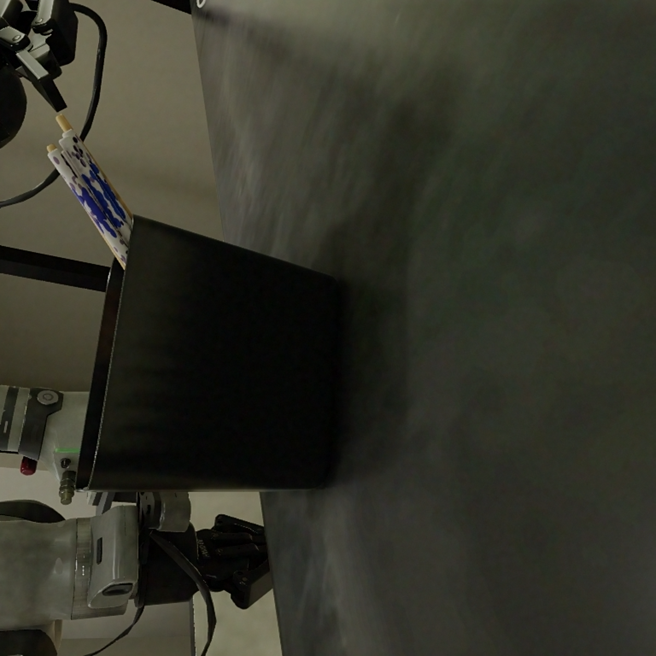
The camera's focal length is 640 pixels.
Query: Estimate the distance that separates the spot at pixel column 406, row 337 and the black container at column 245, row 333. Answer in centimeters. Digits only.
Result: 9.2
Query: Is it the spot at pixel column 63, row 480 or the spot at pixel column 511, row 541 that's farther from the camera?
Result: spot at pixel column 63, row 480
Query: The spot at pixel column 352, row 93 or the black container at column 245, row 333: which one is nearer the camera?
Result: black container at column 245, row 333
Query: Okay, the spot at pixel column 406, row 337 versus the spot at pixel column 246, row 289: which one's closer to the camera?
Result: spot at pixel column 406, row 337
